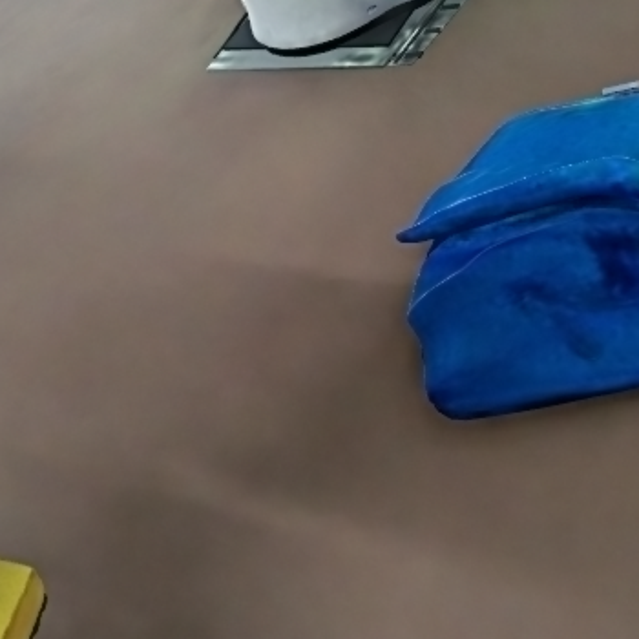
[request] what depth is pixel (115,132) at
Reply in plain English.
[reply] Roughly 29.5 inches.
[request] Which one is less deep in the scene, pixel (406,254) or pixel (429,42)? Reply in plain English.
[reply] Pixel (406,254) is closest.
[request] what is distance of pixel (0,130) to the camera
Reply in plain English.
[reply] Estimated at 33.1 inches.
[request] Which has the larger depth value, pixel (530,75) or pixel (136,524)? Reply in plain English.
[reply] Pixel (530,75) is further.
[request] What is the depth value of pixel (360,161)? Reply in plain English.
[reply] Somewhere near 23.4 inches.
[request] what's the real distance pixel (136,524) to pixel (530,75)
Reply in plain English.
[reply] That's roughly 14.0 inches.
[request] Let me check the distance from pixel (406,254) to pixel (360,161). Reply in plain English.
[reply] I get 3.9 inches.
